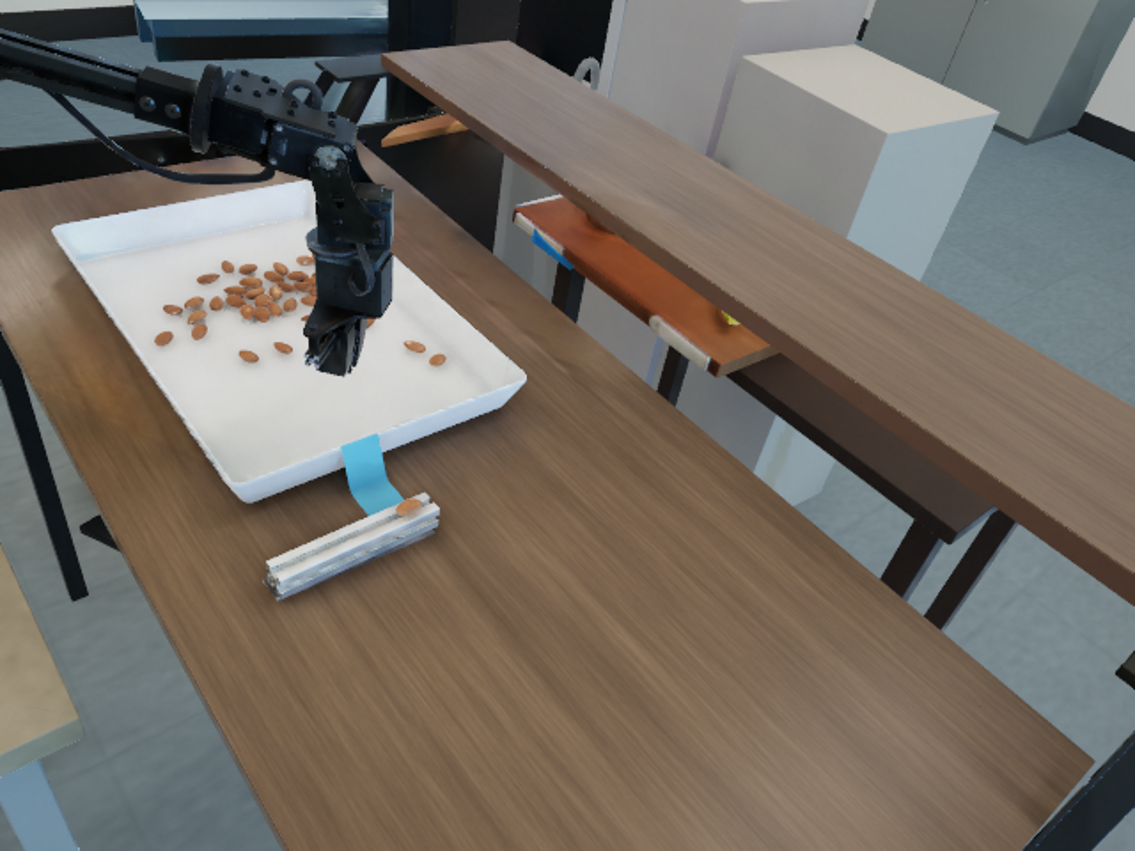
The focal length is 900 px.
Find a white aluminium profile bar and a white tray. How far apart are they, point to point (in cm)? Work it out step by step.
White aluminium profile bar: pixel (314, 569), depth ≈ 58.3 cm
White tray: pixel (203, 380), depth ≈ 72.7 cm
Offset across the image ≈ 18.5 cm
Depth offset = 72.7 − 58.3 = 14.4 cm
Distance = √(offset across the image² + depth offset²) = √(18.5² + 14.4²) = 23.4 cm
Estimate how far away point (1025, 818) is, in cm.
54.5
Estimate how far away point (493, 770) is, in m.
0.516
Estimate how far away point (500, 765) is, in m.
0.519
